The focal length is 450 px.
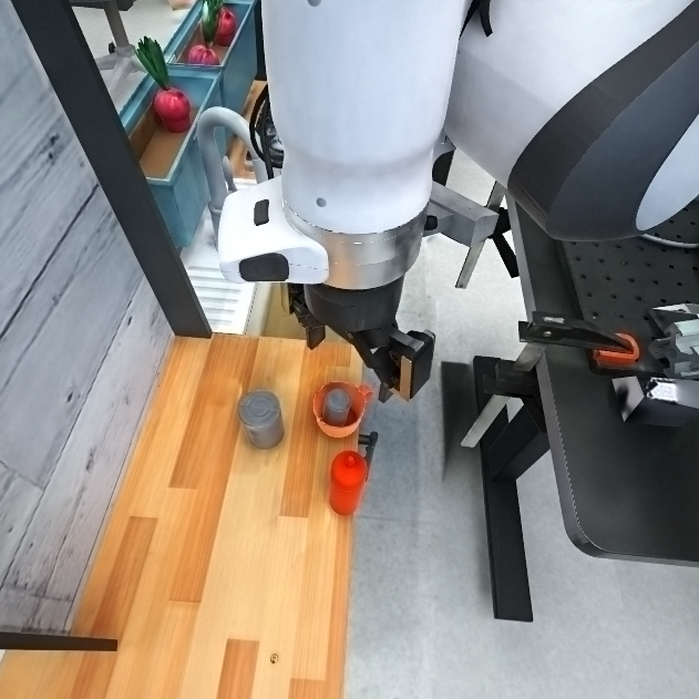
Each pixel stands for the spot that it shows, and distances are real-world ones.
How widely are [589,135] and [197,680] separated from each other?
18.89 inches

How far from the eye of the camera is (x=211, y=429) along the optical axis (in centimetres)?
51.5

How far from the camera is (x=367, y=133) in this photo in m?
0.193

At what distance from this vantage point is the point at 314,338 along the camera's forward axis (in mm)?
444

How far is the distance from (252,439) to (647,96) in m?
0.430

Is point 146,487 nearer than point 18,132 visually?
No

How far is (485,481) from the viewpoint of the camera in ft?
3.277

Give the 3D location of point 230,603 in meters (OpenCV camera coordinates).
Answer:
(-0.111, 0.237, 0.420)

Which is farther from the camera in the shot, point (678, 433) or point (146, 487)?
point (146, 487)

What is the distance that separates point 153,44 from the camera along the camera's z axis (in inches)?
21.89

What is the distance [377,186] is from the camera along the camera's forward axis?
221 mm

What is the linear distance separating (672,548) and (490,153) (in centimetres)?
32.2

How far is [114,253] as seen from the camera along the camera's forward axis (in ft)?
1.400

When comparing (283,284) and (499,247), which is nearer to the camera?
(283,284)

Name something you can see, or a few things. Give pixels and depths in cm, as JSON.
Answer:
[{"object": "red bottle", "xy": [349, 481], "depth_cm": 39.6}, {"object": "toy radish", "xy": [180, 110], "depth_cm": 61.0}, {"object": "large grey cylinder", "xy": [264, 410], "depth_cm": 46.3}]

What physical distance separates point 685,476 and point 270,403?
0.373 m

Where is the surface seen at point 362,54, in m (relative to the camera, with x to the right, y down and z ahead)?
(0.005, -0.111, 0.168)

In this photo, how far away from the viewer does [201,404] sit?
53.2 cm
